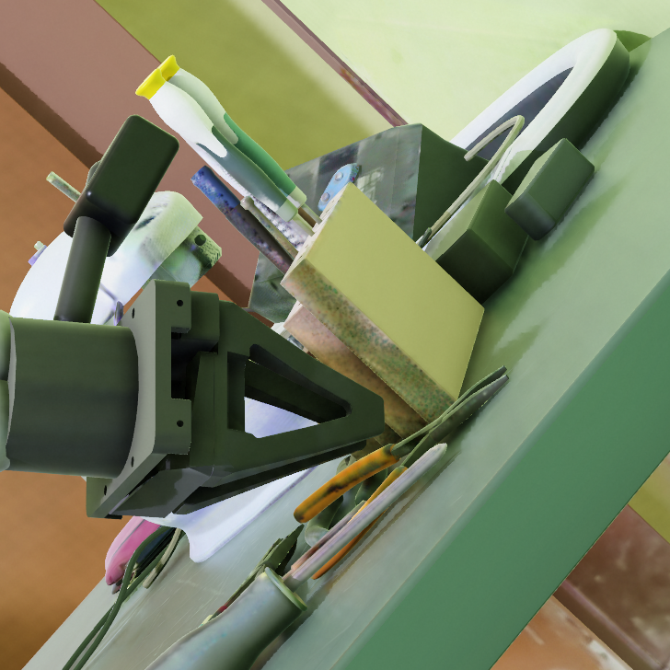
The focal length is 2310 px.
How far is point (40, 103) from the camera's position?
99.11 inches

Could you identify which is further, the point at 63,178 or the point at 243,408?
the point at 63,178

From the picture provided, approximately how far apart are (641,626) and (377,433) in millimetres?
1799

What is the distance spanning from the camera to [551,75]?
4.499 ft

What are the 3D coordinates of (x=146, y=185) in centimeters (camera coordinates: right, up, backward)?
(-7.1, 5.6, -87.0)

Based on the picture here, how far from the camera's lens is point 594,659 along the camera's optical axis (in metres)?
2.531

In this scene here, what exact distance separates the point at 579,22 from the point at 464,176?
143 mm

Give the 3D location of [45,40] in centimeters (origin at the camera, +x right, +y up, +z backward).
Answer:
(-31.6, 32.2, -252.6)

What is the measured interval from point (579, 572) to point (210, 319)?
71.67 inches

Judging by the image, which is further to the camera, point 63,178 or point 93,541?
point 63,178

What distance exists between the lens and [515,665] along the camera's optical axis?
97.27 inches

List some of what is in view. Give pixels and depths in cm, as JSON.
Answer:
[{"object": "orange handled pliers", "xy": [340, 485], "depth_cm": 93.6}, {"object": "big grey-green screwdriver", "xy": [215, 664], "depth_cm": 85.3}, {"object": "beige cable", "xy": [515, 123], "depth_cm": 122.9}, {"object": "dark green cord", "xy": [113, 611], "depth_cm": 122.8}, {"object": "white dark grey screwdriver", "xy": [252, 180], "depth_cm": 98.0}, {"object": "dark green block", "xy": [543, 190], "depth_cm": 108.7}]

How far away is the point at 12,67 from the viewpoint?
8.248 ft

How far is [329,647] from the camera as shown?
79.7cm

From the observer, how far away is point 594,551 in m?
2.618

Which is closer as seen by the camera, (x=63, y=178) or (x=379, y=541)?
(x=379, y=541)

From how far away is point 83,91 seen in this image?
99.62 inches

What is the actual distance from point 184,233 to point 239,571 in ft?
0.556
